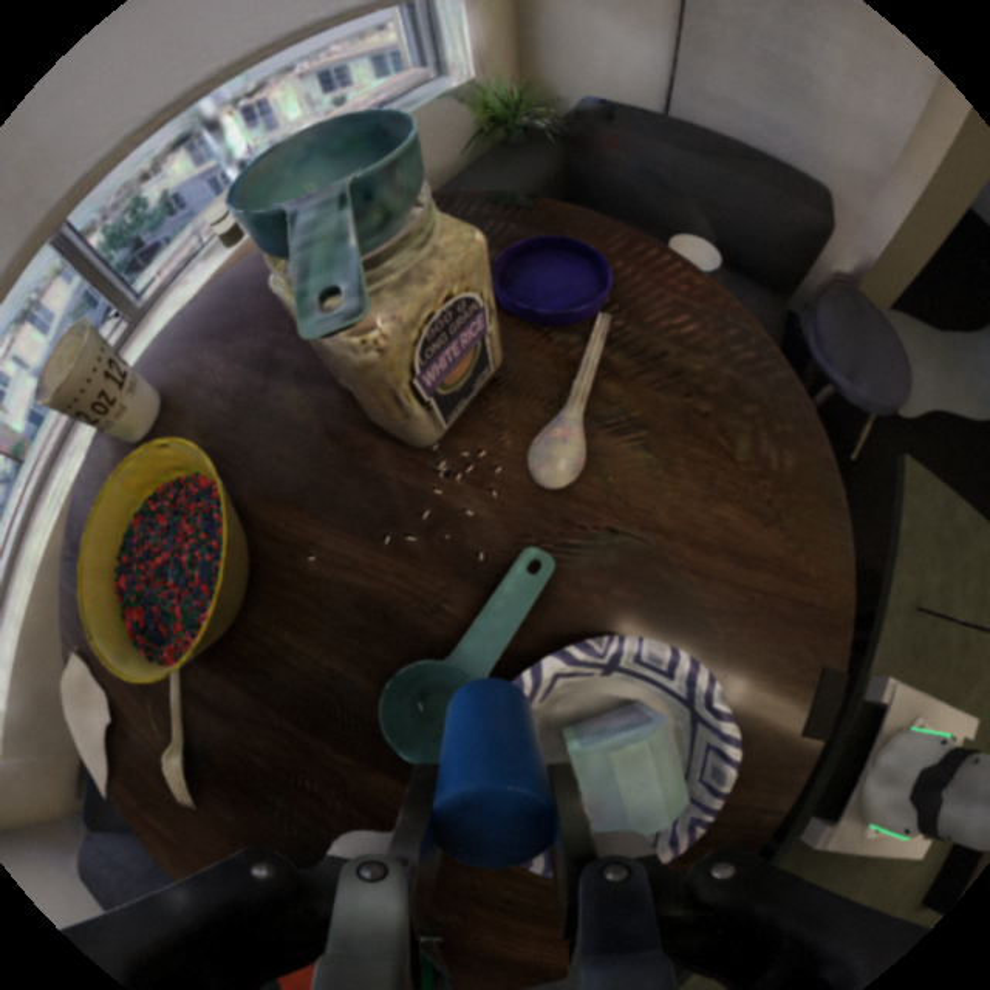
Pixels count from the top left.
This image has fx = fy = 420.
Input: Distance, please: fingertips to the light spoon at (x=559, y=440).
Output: ~0.214 metres
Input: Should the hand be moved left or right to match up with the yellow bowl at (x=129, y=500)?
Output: Left
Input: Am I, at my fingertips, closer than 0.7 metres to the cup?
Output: Yes
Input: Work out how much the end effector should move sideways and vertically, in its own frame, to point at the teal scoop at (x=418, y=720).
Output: Left: 0.046 metres and down: 0.052 metres
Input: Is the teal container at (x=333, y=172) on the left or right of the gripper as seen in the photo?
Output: Left
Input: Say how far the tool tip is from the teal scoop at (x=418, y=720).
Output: ~0.152 metres
